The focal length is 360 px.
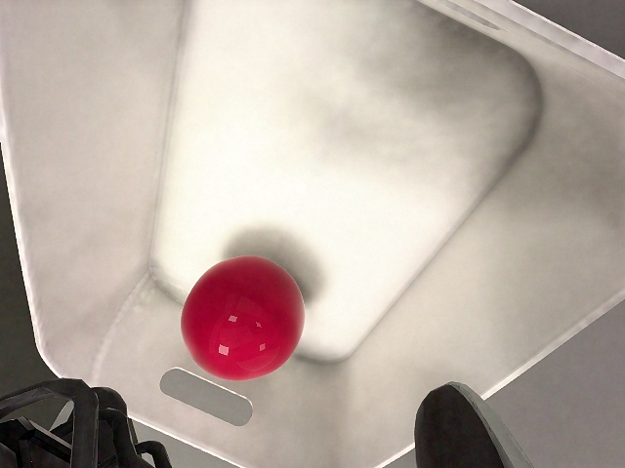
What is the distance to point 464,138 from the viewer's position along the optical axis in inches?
7.09

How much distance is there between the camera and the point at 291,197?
22.2 cm

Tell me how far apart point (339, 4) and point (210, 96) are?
0.081 m

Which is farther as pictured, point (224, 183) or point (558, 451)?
point (558, 451)

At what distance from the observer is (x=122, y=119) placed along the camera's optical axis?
175 mm

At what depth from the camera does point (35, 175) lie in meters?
0.147

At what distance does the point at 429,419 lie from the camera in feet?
0.354

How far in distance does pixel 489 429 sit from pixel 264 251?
0.588 feet

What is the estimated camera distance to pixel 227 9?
172 mm

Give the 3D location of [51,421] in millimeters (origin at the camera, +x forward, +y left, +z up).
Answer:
(617, 442, -318)

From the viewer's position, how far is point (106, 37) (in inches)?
5.64

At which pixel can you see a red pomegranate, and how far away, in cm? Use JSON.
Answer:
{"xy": [223, 313], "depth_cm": 20.0}

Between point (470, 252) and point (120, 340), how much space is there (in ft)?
0.789

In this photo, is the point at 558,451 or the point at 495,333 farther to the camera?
the point at 558,451

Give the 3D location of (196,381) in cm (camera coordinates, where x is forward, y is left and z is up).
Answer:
(37.7, 12.0, -15.3)

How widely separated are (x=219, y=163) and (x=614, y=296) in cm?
19.5

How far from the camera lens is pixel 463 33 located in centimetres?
15.6

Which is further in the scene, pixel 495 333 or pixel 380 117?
pixel 380 117
